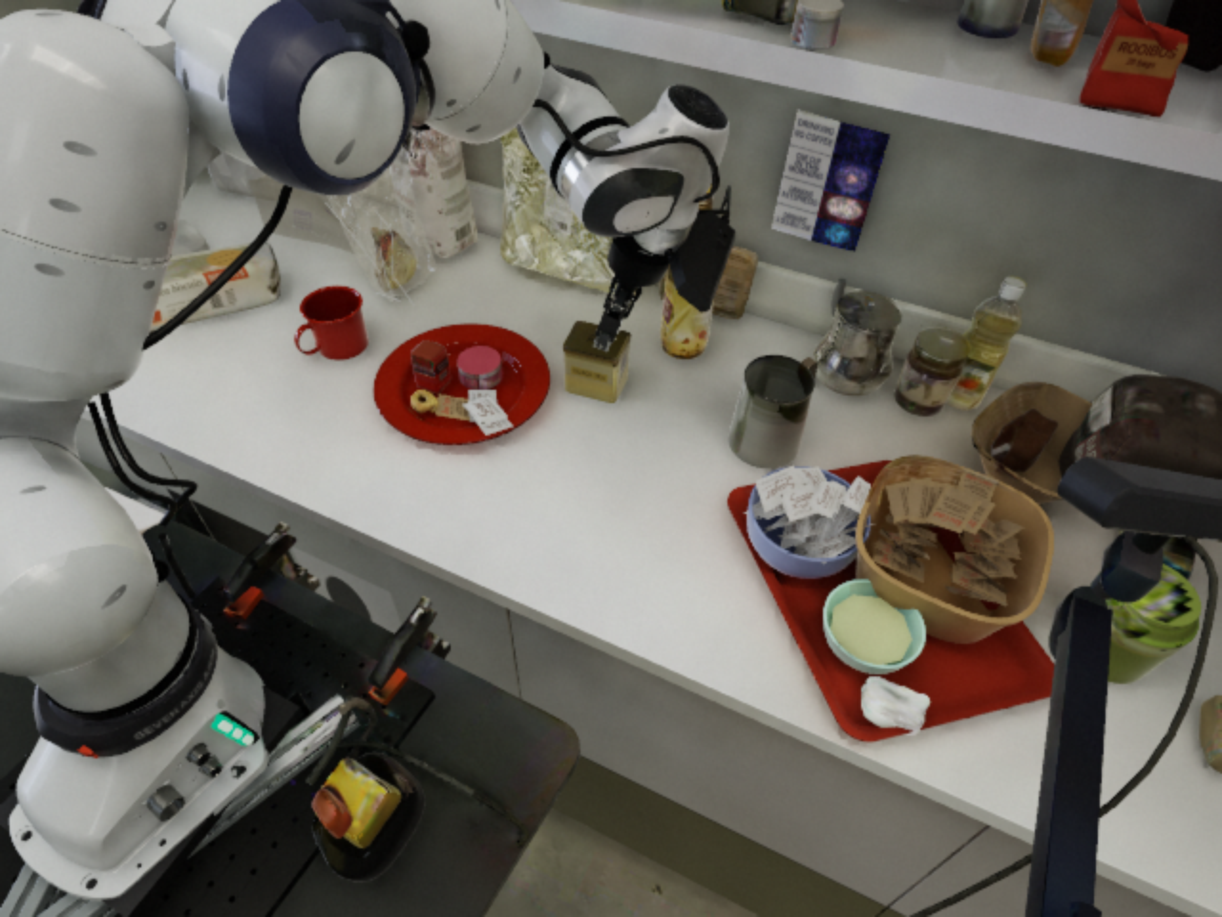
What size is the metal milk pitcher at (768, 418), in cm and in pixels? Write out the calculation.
True span ≈ 15.6 cm
Endpoints: (757, 467), (784, 355)
Span in the image = √((784 - 757)² + (467 - 355)²) = 115 px
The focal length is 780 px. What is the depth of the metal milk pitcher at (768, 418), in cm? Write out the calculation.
Distance = focal length × true span / span in the image = 780 × 15.6 / 115 = 105.8 cm
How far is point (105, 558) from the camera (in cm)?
44.2
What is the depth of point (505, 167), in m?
1.296
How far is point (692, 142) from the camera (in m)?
0.748
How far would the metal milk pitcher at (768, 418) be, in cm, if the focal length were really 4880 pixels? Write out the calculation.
Distance = focal length × true span / span in the image = 4880 × 15.6 / 115 = 662.0 cm
